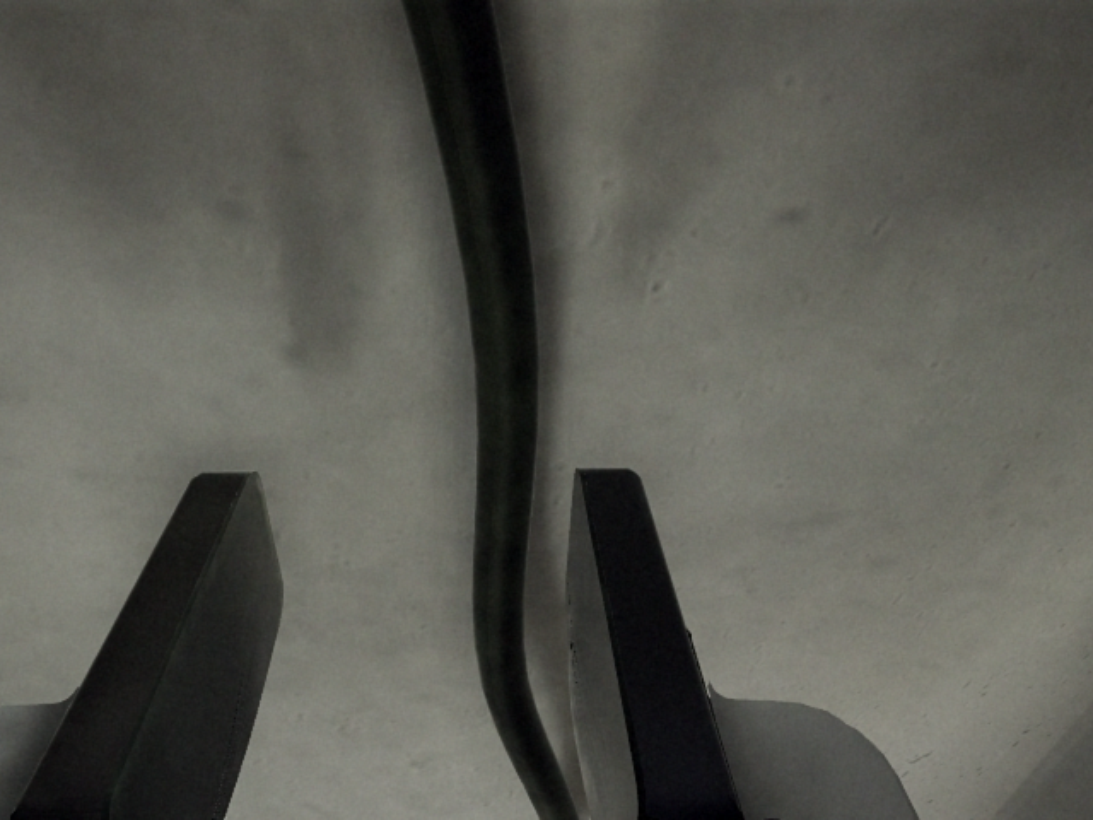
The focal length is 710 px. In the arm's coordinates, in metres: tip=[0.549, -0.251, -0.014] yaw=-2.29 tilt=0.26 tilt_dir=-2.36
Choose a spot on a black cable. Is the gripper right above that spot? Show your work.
Black cable: pixel (451, 55)
Going straight down, the gripper lands at: (386, 404)
Error right in the image ≈ 0.006 m
Error up in the image ≈ 0.049 m
Image right, in the arm's axes = (cos(yaw), sin(yaw)) = (cos(-2.29), sin(-2.29)) = (-0.659, -0.752)
Image up, in the arm's axes = (-sin(yaw), cos(yaw)) = (0.752, -0.659)
Move = error right · image right + error up · image up = 0.006 · (-0.659, -0.752) + 0.049 · (0.752, -0.659) = (0.033, -0.037) m
Goal = tip + move = (0.549, -0.251) + (0.033, -0.037) = (0.582, -0.288) m
Length of the move = √(0.033² + (-0.037)²) = 0.050 m
Lined up (within 0.02 m)? 0.050 ≥ 0.02, so no
